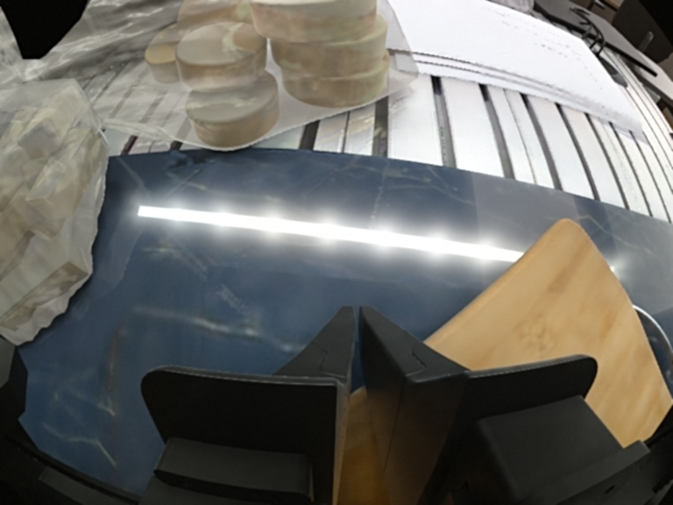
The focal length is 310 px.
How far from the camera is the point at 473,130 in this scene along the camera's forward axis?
173 millimetres

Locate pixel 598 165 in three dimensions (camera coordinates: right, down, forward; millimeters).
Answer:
(207, -69, 174)

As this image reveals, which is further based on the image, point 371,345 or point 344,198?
point 344,198

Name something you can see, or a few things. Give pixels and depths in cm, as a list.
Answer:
- paper sheets (491, 80): 19.9 cm

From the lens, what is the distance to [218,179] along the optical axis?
0.485ft

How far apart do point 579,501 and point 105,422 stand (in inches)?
6.33

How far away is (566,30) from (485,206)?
1.585 feet

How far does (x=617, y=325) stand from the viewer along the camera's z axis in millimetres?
103

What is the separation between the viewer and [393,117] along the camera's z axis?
173mm

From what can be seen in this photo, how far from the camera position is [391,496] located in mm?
62

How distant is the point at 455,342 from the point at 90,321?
16.3 centimetres

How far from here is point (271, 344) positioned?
0.12m

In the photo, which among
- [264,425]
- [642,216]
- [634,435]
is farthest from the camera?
[642,216]

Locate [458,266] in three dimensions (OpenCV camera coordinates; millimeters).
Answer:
(56, 7, 133)

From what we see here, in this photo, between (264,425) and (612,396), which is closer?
(264,425)

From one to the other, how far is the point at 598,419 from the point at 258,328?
0.11 m

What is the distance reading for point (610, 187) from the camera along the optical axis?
165 millimetres

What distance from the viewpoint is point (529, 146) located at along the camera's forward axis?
0.17 metres
